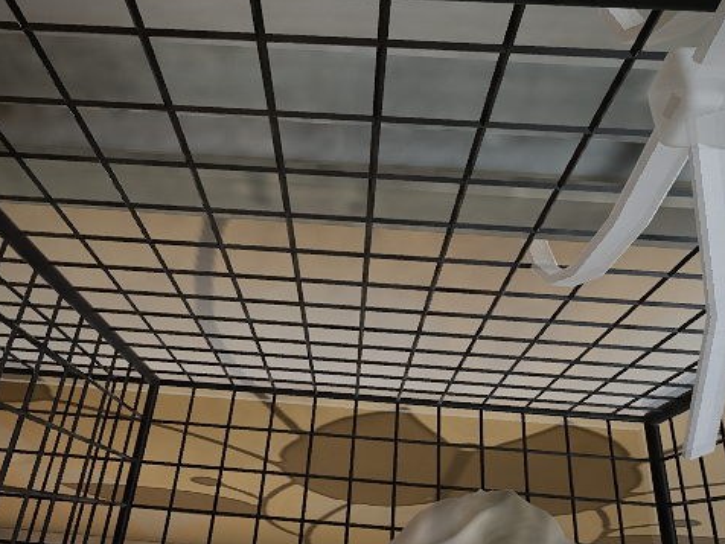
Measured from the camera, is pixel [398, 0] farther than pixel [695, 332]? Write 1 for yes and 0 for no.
0
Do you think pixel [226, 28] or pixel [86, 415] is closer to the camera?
pixel [226, 28]
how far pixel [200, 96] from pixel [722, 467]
roughly 25.4 centimetres
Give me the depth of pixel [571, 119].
roughly 7.0 centimetres
